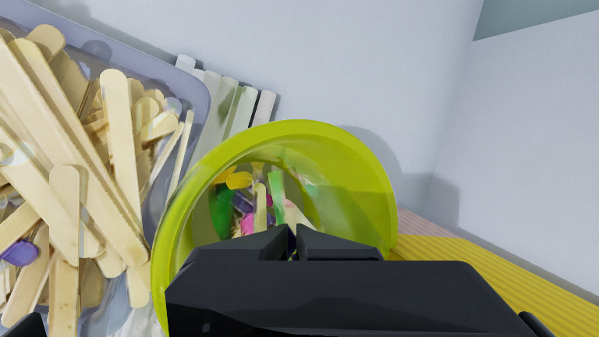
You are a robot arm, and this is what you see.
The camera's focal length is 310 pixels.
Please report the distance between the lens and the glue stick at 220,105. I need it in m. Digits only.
0.195
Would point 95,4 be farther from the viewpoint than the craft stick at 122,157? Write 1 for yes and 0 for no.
1
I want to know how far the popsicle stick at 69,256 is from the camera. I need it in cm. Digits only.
12.3
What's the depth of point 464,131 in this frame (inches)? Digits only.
11.9
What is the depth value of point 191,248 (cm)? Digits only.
19.0
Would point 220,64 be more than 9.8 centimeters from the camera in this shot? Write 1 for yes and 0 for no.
1
